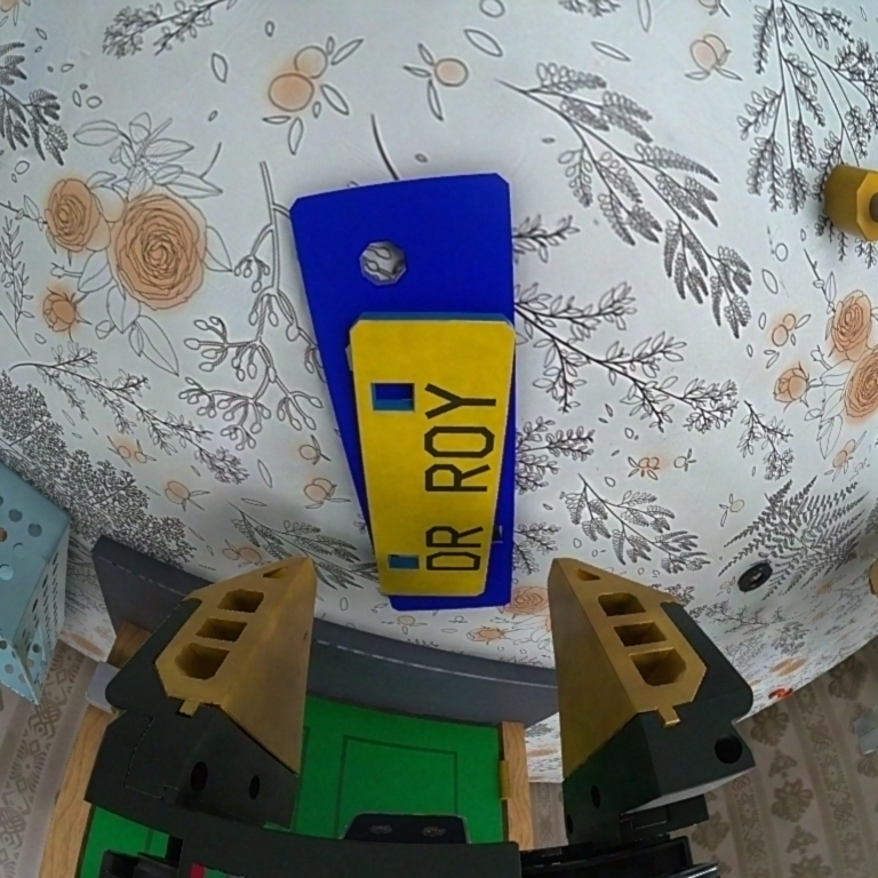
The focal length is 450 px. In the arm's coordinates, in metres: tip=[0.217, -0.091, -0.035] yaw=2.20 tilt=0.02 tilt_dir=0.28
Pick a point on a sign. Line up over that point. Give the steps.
Sign: at (455, 233)
Spot straight below the gripper: (431, 493)
Gap right in the picture ≈ 0.008 m
Gap up in the picture ≈ 0.084 m
Picture right, in the arm's axes = (cos(yaw), sin(yaw)) = (cos(2.20), sin(2.20)) = (-0.589, 0.808)
Picture up, in the arm's axes = (-sin(yaw), cos(yaw)) = (-0.808, -0.589)
Move = gap right · picture right + gap up · picture up = 0.008 · (-0.589, 0.808) + 0.084 · (-0.808, -0.589) = (-0.073, -0.043) m
Goal = tip + move = (0.217, -0.091) + (-0.073, -0.043) = (0.144, -0.134) m
Length of the move = √((-0.073)² + (-0.043)²) = 0.085 m
Already lined up (within 0.02 m)? 0.085 ≥ 0.02, so no
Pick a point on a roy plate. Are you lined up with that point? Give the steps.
Roy plate: at (455, 416)
Spot straight below the gripper: (431, 493)
Gap right in the picture ≈ 0.007 m
Gap up in the picture ≈ 0.031 m
Picture right, in the arm's axes = (cos(yaw), sin(yaw)) = (cos(2.20), sin(2.20)) = (-0.589, 0.808)
Picture up, in the arm's axes = (-sin(yaw), cos(yaw)) = (-0.808, -0.589)
Move = gap right · picture right + gap up · picture up = 0.007 · (-0.589, 0.808) + 0.031 · (-0.808, -0.589) = (-0.029, -0.013) m
Goal = tip + move = (0.217, -0.091) + (-0.029, -0.013) = (0.188, -0.104) m
Length of the move = √((-0.029)² + (-0.013)²) = 0.032 m
Lined up (within 0.02 m)? 0.032 ≥ 0.02, so no
